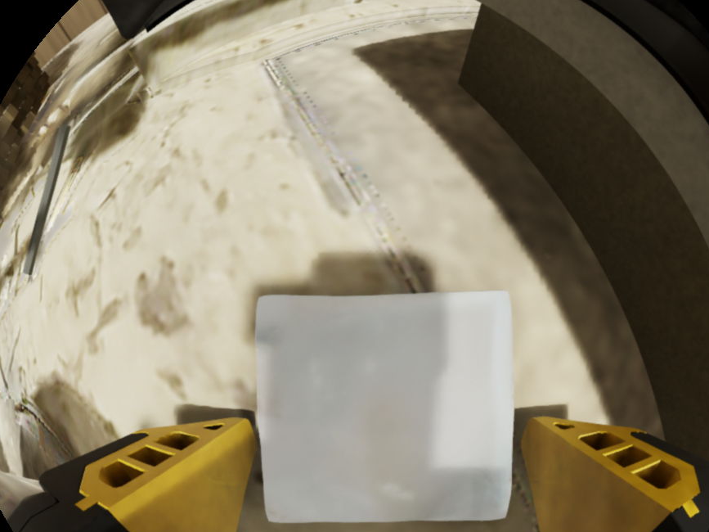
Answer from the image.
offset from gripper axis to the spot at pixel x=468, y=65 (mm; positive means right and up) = [+41, +147]
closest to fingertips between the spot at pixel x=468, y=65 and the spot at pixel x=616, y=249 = spot at pixel x=616, y=249
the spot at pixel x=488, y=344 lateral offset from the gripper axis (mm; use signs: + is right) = +32
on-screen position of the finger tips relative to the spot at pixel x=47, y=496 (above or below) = above
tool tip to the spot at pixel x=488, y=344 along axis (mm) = 12
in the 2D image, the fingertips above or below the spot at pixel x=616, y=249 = below
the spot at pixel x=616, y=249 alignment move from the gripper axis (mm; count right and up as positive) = [+95, +60]
